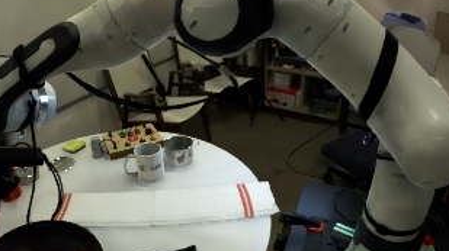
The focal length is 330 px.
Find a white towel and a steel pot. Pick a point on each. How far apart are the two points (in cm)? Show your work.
White towel: pixel (178, 205), depth ≈ 86.9 cm
Steel pot: pixel (180, 155), depth ≈ 101.4 cm
Difference across the image ≈ 11.8 cm
Depth difference = 101.4 - 86.9 = 14.5 cm
Straight-line distance = √(difference across the image² + depth difference²) = √(11.8² + 14.5²) = 18.7 cm
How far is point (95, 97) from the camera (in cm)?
221.9
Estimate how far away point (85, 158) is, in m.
1.10
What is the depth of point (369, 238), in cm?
47.9
